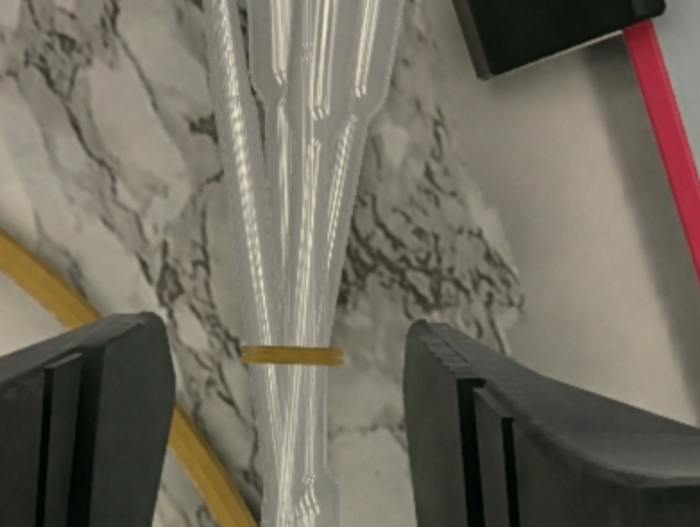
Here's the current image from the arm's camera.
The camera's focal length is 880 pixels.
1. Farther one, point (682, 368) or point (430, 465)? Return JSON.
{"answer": "point (682, 368)"}
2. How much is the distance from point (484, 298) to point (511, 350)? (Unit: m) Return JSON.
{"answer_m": 0.012}
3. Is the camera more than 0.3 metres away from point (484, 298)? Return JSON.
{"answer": false}
